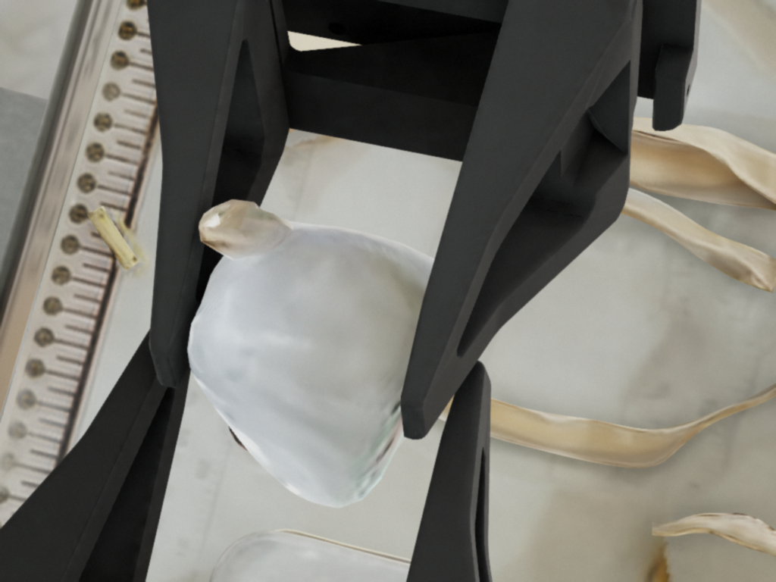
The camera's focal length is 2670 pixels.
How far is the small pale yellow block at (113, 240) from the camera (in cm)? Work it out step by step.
True size ≈ 2.1 cm
Edge pixels: (94, 210), (131, 266)
Size in the image = √((131 - 94)² + (266 - 210)²) = 67 px
Depth = focal length × true size / size in the image = 2670 × 2.1 / 67 = 83.7 cm
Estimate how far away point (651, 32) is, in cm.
50.2
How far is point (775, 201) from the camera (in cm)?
80.2
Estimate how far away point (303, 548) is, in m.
0.71
